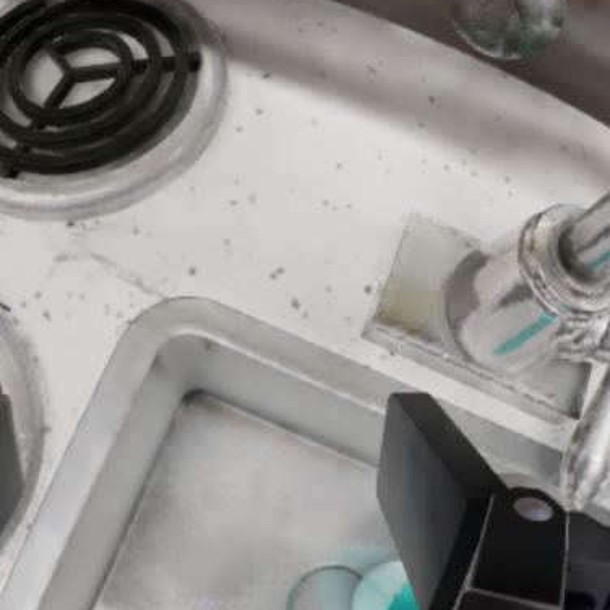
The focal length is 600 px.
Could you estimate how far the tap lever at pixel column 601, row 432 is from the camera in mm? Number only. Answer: 190
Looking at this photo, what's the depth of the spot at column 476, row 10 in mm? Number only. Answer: 189
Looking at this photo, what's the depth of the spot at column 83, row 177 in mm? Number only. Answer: 223
